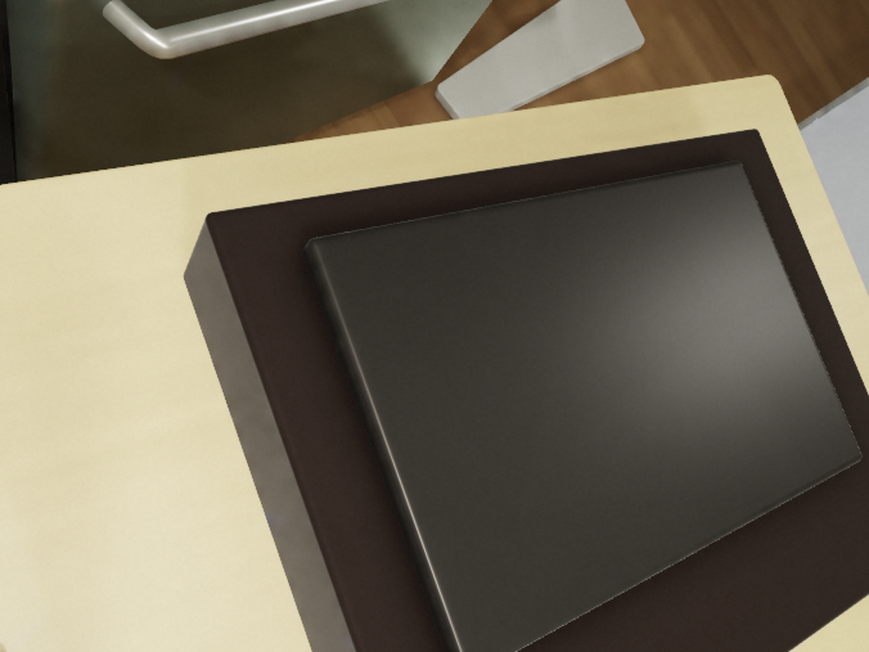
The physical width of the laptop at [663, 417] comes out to 234 mm.
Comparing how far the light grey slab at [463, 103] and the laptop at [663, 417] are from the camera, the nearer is the laptop.
